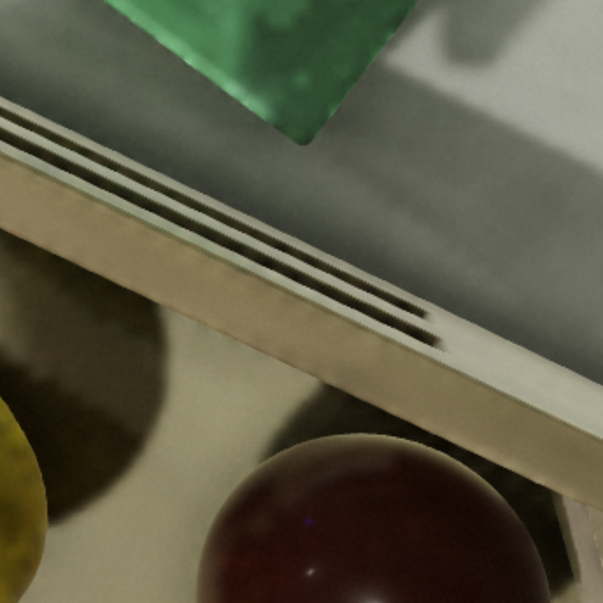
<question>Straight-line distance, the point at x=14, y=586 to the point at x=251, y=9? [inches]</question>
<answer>3.5in</answer>
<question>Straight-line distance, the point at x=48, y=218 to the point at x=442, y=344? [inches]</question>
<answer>2.3in</answer>
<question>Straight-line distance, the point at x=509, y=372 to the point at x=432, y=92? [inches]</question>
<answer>2.1in</answer>
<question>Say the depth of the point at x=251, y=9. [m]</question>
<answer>0.152m</answer>
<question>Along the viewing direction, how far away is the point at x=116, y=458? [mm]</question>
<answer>212mm</answer>
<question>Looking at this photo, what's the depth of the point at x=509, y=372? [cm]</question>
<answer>17.8cm</answer>
